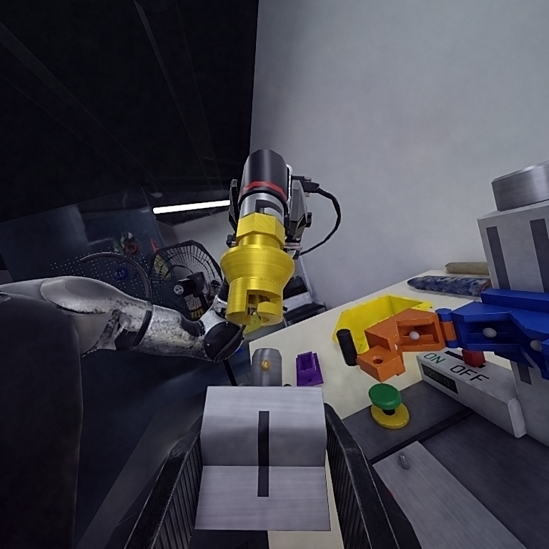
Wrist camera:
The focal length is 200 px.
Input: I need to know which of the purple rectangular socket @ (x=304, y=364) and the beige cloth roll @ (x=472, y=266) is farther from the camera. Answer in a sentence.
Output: Of the purple rectangular socket @ (x=304, y=364) and the beige cloth roll @ (x=472, y=266), the one sitting further away is the beige cloth roll.
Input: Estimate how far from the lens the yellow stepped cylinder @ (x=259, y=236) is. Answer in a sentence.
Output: Along the camera's viewing axis, the yellow stepped cylinder @ (x=259, y=236) is 112 mm out.
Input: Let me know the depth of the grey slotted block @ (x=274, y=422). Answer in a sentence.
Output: The z-distance from the camera to the grey slotted block @ (x=274, y=422) is 72 mm.
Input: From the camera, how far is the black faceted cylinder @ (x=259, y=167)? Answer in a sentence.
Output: The z-distance from the camera to the black faceted cylinder @ (x=259, y=167) is 134 mm.
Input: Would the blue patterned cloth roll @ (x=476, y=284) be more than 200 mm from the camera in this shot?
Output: yes
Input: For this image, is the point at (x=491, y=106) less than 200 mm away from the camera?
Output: no
